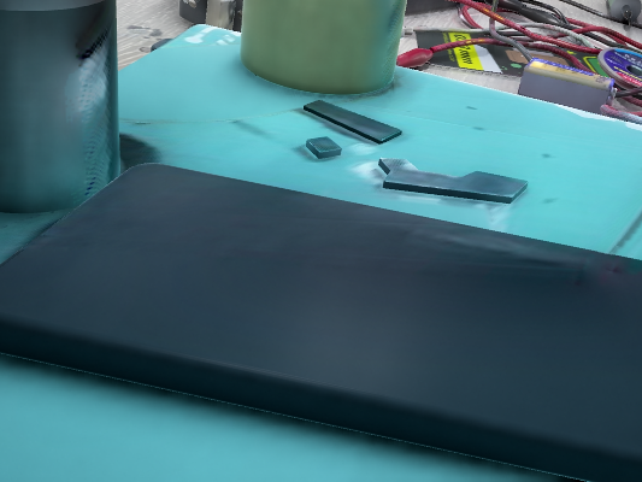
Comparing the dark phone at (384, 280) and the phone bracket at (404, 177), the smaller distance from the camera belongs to the dark phone.
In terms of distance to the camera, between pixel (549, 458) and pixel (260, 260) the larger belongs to pixel (260, 260).
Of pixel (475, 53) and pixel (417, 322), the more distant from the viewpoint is pixel (475, 53).
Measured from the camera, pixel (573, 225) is 22 centimetres away.
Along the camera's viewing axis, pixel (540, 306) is 17 centimetres out.
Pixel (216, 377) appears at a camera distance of 14 centimetres.
